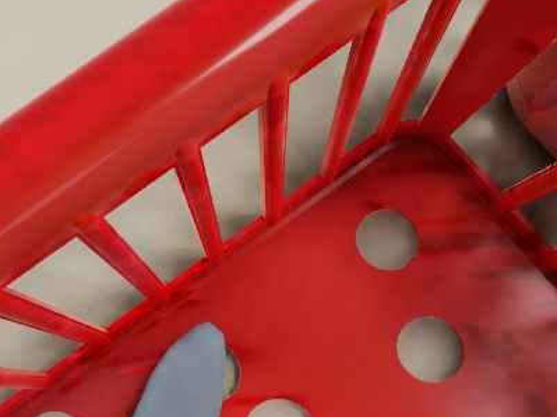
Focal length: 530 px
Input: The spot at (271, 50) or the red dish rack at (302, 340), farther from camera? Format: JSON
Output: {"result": "red dish rack at (302, 340)"}
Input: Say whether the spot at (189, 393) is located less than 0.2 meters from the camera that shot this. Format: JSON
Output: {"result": true}
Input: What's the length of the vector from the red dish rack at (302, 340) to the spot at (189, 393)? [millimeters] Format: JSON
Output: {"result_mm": 28}
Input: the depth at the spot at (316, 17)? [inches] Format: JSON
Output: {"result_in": 2.7}
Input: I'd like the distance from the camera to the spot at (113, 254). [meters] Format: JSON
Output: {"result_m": 0.076}
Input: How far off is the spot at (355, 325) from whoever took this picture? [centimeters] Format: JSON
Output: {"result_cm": 12.2}
